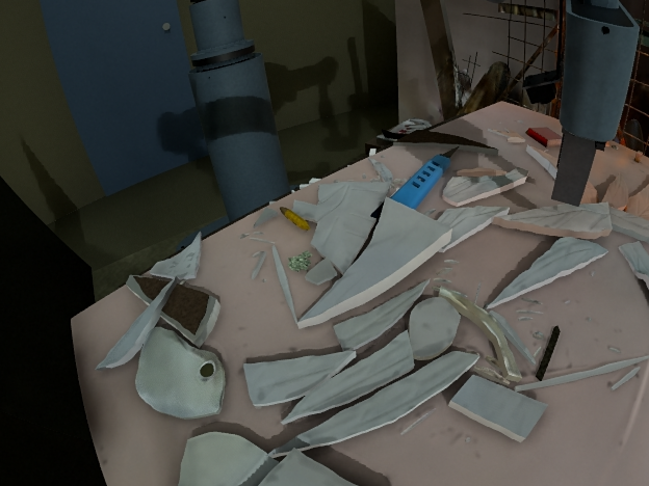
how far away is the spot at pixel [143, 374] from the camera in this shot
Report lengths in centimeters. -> 22.7
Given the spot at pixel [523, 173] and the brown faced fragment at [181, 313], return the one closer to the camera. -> brown faced fragment at [181, 313]
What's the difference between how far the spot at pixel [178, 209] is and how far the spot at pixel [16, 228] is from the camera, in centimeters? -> 88.8
